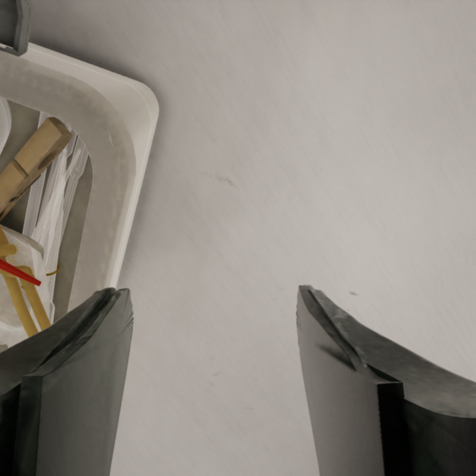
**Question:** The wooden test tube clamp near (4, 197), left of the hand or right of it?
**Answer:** left

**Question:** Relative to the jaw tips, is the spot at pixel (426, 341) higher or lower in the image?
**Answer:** lower

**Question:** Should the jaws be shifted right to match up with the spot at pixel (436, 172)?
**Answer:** yes

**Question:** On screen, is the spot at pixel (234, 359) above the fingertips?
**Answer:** no

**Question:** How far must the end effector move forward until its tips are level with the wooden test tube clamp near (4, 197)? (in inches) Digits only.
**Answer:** 5.5

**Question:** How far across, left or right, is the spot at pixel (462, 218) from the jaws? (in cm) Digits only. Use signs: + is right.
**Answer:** 15.2

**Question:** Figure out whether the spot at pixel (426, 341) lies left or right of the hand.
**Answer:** right

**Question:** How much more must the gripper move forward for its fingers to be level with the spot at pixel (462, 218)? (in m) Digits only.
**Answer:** 0.128

